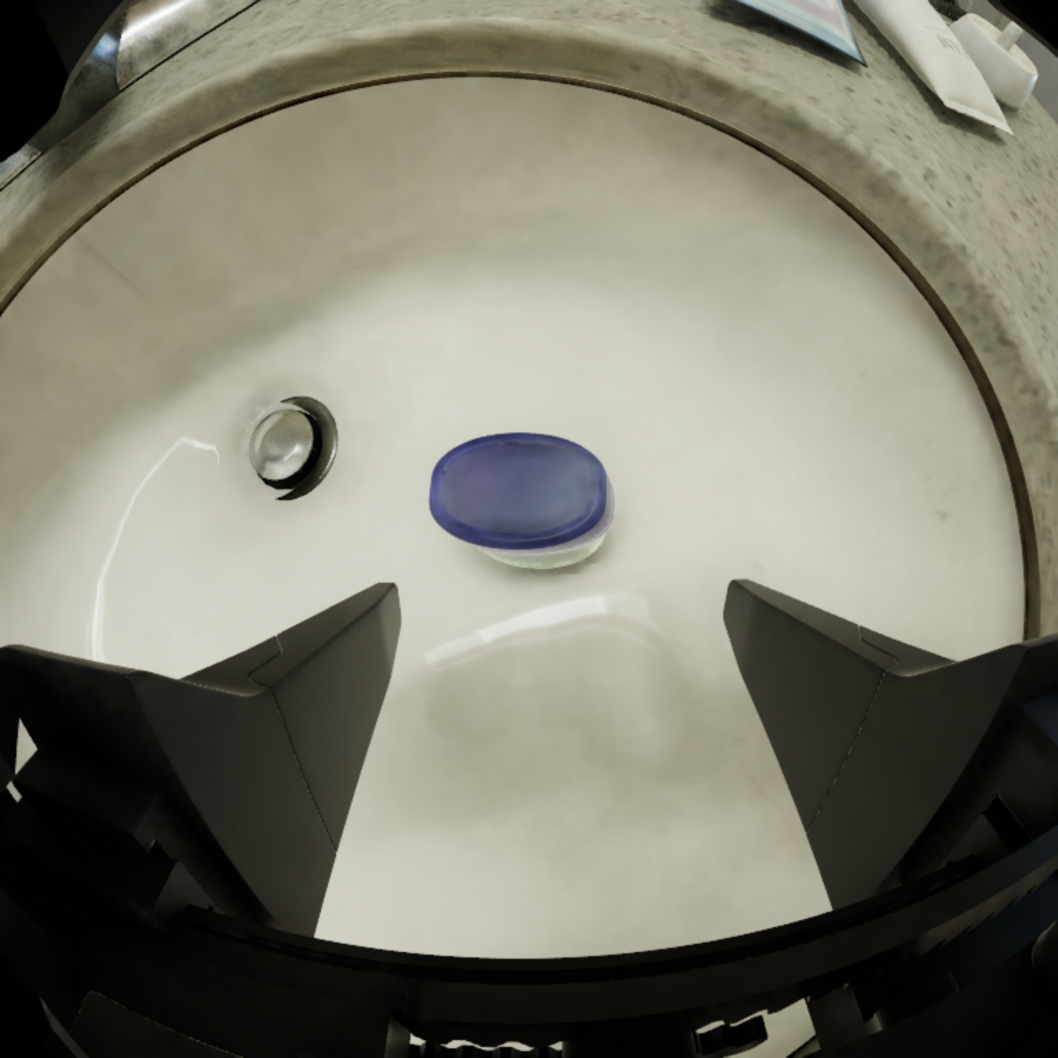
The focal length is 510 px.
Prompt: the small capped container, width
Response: 0.055 m.

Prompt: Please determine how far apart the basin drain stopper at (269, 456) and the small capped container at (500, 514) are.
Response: 0.135 m.

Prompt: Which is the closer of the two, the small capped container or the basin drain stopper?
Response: The small capped container.

